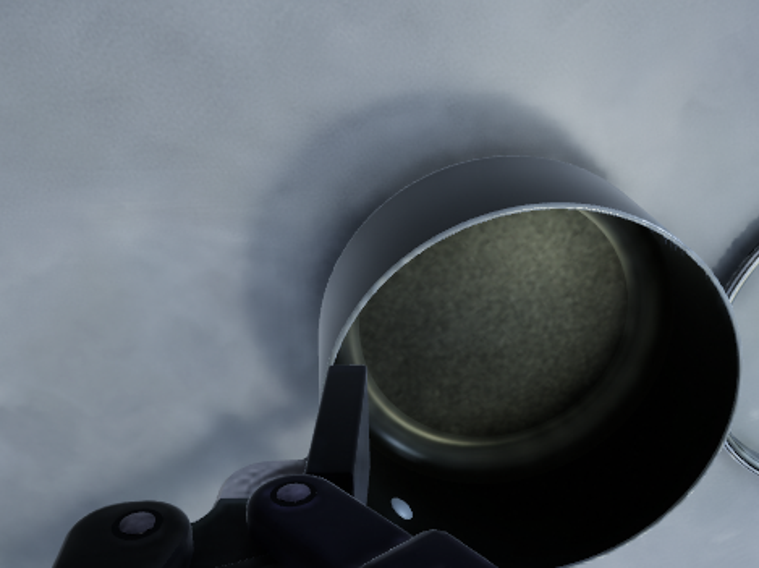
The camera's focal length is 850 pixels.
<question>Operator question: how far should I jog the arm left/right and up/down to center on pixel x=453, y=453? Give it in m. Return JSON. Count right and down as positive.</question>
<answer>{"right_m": -0.019, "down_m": 0.143}</answer>
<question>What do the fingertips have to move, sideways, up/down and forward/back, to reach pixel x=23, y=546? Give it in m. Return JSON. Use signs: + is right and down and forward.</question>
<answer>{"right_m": -0.223, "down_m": 0.180, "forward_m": 0.191}</answer>
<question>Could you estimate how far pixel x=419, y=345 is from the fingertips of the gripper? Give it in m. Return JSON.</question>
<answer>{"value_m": 0.225}</answer>
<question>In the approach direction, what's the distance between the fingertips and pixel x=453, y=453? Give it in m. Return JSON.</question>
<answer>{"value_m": 0.209}</answer>
